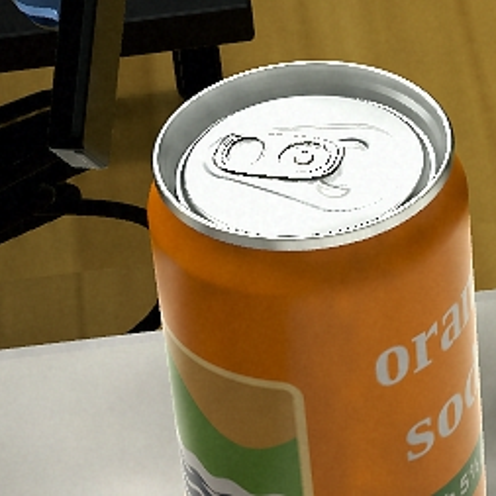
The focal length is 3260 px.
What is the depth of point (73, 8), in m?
0.617
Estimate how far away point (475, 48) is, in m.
2.296
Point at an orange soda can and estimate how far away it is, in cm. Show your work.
Position in the image: (344, 232)
Opposite edges: (158, 292), (472, 273)
Size in the image = sqrt((472 - 158)^2 + (292 - 273)^2) = 315 px
Real size: about 5.7 cm
Depth = focal length * real size / size in the image = 3260 * 5.7 / 315 = 59.0 cm
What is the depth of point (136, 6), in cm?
217.7
